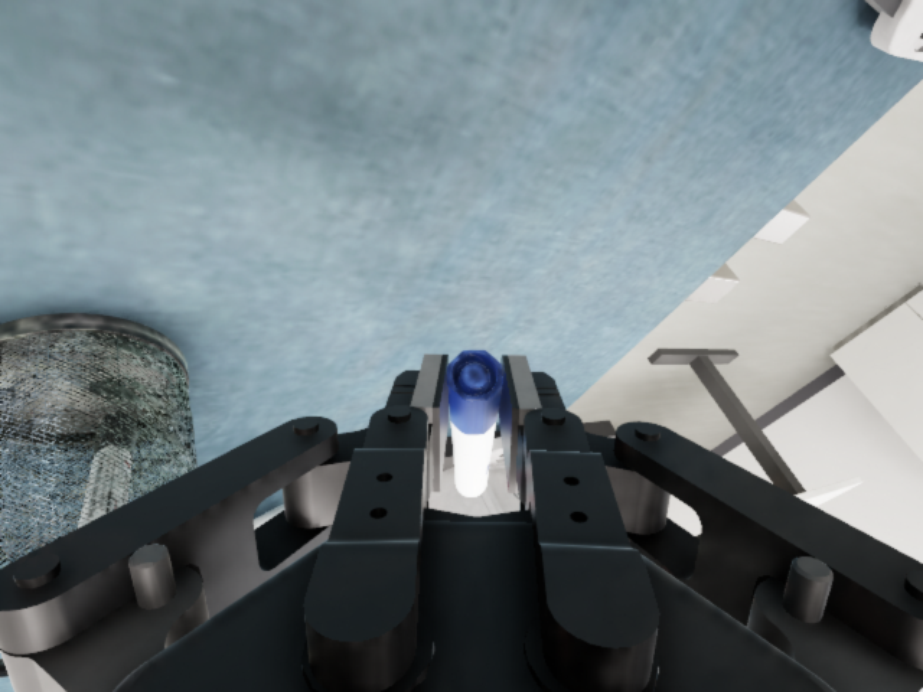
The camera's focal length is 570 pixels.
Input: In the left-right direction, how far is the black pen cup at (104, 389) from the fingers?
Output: Left: 13 centimetres.
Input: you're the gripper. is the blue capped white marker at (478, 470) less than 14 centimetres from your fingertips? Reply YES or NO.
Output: YES.
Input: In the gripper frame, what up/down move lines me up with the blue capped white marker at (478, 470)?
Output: Down: 5 centimetres.
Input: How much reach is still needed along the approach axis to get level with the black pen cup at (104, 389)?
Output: Approx. 4 centimetres.
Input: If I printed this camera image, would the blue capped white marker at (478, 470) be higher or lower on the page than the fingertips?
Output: Lower.
